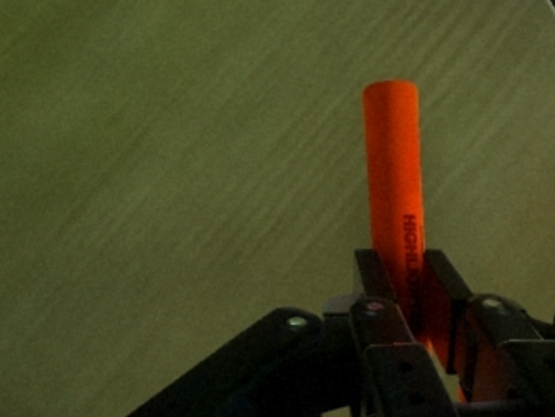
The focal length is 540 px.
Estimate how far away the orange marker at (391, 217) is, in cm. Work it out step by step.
Physical size ~ 1.6 cm
Edge pixels: (370, 219), (423, 216)
Apparent size = sqrt((423 - 370)**2 + (219 - 216)**2) = 53 px
Depth = focal length * physical size / apparent size = 540 * 1.6 / 53 = 16.3 cm
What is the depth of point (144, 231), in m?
0.221
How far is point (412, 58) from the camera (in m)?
0.232
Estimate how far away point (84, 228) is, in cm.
22.1
